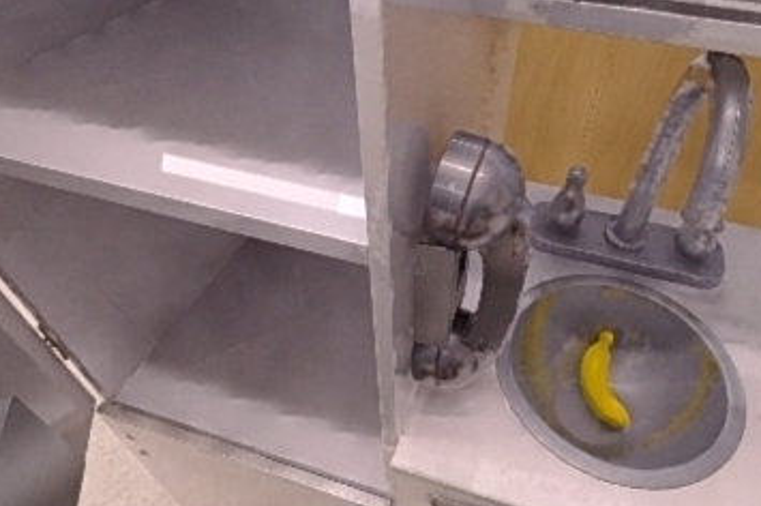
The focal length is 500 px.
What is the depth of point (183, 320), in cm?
44.1
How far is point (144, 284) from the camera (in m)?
0.39
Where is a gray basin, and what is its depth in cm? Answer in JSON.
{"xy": [652, 453], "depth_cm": 33.6}
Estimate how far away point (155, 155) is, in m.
0.21
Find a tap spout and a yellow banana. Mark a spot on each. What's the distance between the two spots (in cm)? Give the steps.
Tap spout: pixel (734, 123), depth: about 23.7 cm
Yellow banana: pixel (597, 369), depth: about 37.3 cm
Difference in the image plane: about 14.4 cm
Depth difference = 37.3 - 23.7 = 13.6 cm
Total distance = sqrt(difference in the image plane^2 + depth difference^2) = sqrt(14.4^2 + 13.6^2) = 19.8 cm
